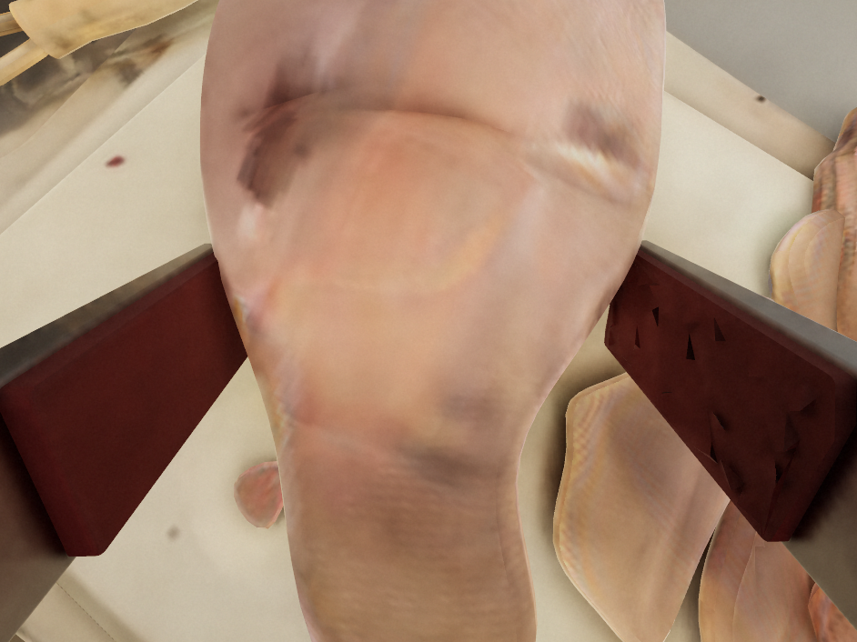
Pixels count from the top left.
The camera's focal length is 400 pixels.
In the gripper's frame, the chicken scrap @ x=263, y=506 sits relative to its pointing line, up or down, at 8 centimetres down.
To bring the tool in line with the chicken scrap @ x=263, y=506, nudge it left.
